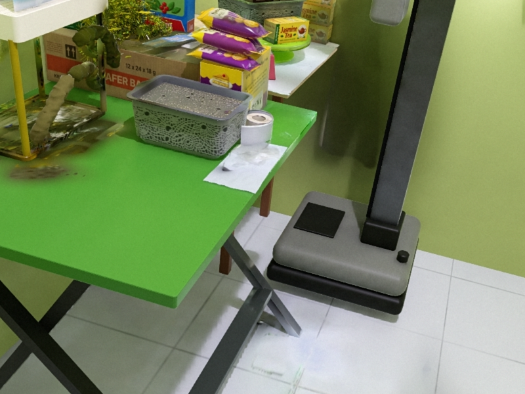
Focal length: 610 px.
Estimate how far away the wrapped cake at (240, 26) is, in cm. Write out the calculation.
Actual span: about 16.4 cm
Edge pixels: (201, 13), (266, 35)
Span in pixels = sqrt((266 - 201)^2 + (35 - 13)^2) = 69 px
Depth = focal length * actual span / span in pixels = 610 * 16.4 / 69 = 145.0 cm
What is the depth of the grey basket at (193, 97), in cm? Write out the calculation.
Actual span: about 25.9 cm
Edge pixels: (137, 84), (245, 109)
Span in pixels = sqrt((245 - 137)^2 + (109 - 84)^2) = 111 px
Depth = focal length * actual span / span in pixels = 610 * 25.9 / 111 = 142.3 cm
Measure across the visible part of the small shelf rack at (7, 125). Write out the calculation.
Actual span: about 29.6 cm
Edge pixels: (17, 11), (17, 160)
Span in pixels = 160 - 11 = 149 px
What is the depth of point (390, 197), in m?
2.07
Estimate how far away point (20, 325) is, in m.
1.21
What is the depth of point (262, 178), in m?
1.31
